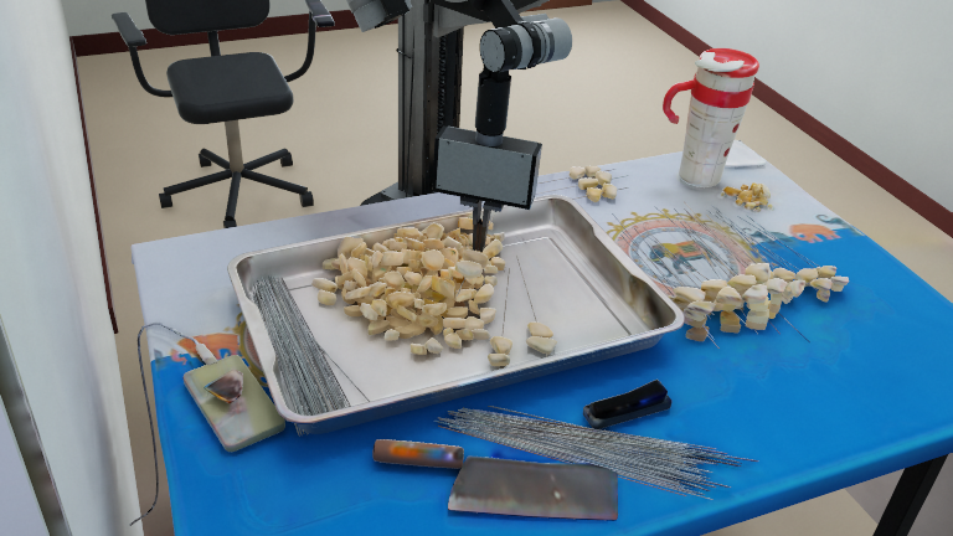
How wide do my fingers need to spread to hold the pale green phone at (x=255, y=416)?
About 0.3 feet across.
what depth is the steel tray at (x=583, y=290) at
4.8 feet from the camera.
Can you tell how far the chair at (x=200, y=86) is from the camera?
Close to 9.0 feet.
